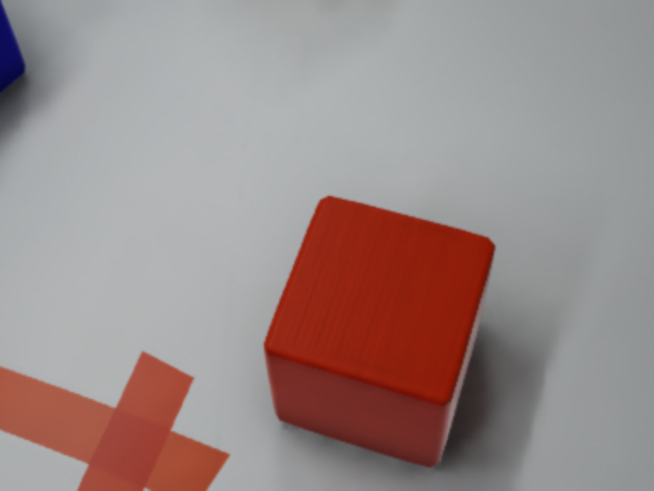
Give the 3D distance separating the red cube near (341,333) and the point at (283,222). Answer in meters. 0.08 m.
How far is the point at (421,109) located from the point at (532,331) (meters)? 0.09 m.
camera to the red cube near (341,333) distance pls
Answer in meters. 0.28 m.
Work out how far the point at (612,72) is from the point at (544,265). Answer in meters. 0.08 m.
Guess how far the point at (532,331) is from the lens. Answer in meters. 0.33 m.
